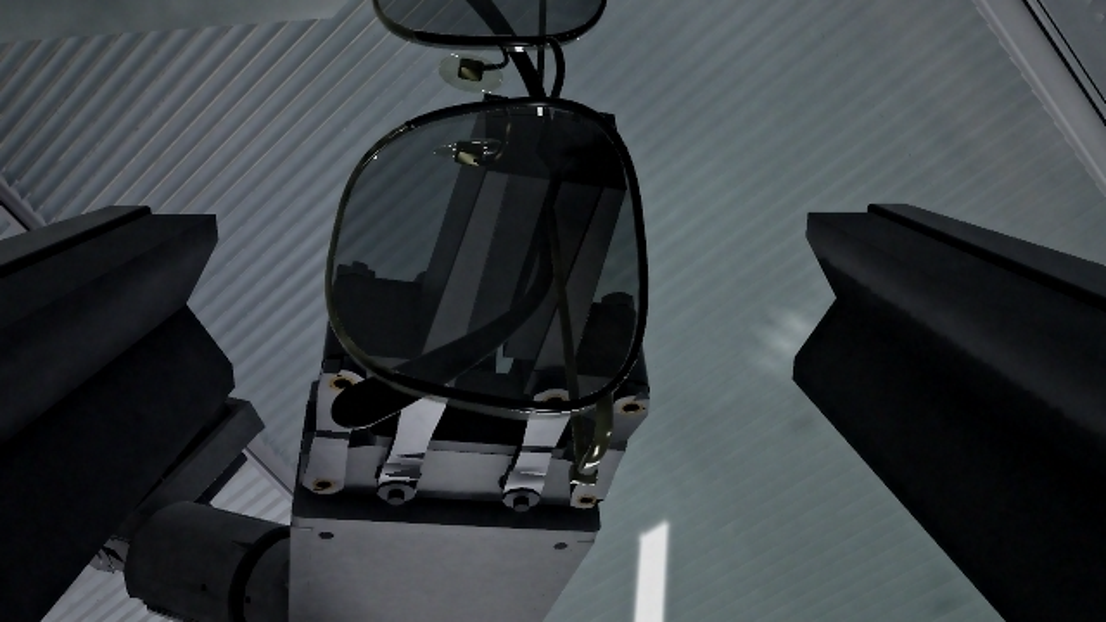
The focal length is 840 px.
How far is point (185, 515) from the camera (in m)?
0.53
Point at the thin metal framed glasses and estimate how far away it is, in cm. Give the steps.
Position in the image: (450, 216)
Opposite edges: (330, 242), (645, 242)
Apparent span = 645 - 330 = 315 px
True span ≈ 4.8 cm
Distance from the camera = focal length · true span / apparent span = 840 · 4.8 / 315 = 12.8 cm
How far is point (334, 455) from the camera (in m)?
0.21
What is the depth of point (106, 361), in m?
0.08
